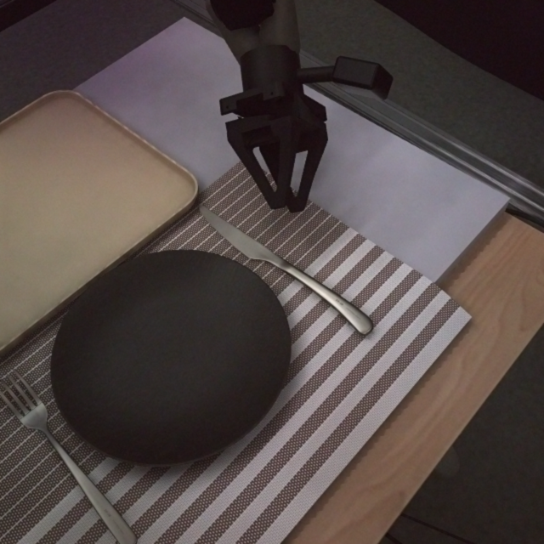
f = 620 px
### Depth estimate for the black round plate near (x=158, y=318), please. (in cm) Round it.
57

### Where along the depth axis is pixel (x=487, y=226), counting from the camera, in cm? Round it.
64

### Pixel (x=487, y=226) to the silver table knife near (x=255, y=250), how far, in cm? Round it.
24

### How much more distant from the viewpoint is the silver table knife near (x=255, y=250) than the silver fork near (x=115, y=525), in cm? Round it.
14

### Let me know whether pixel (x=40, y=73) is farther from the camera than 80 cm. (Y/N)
Y

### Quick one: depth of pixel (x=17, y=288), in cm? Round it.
60

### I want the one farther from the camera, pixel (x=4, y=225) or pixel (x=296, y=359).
pixel (x=4, y=225)

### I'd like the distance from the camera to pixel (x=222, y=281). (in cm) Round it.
59

